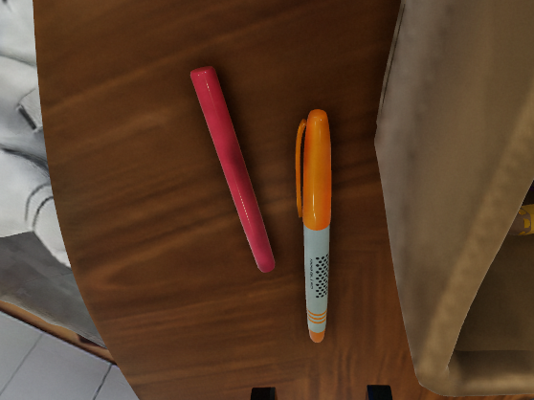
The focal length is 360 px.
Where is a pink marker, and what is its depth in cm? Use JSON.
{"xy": [244, 192], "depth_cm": 15.4}
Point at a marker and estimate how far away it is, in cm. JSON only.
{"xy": [315, 277], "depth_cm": 17.9}
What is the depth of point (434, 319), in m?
0.06
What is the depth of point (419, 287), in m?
0.06
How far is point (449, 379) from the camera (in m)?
0.06
